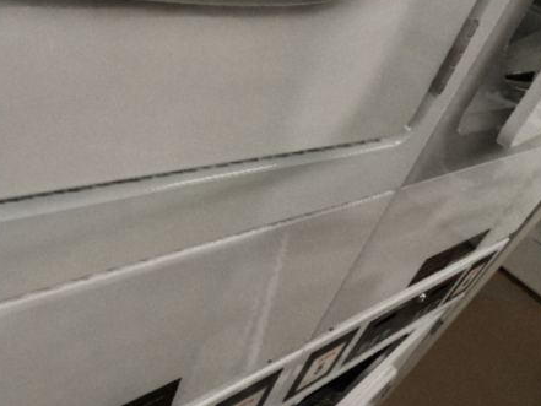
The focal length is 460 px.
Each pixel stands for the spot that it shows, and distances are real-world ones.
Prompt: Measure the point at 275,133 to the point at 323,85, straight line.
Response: 5cm

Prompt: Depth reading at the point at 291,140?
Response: 33cm

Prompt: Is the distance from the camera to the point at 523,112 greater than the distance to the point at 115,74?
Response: yes

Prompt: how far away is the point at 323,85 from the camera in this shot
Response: 31cm

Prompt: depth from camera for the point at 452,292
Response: 109cm

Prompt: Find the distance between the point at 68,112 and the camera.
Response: 20cm

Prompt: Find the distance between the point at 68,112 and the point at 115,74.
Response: 3cm

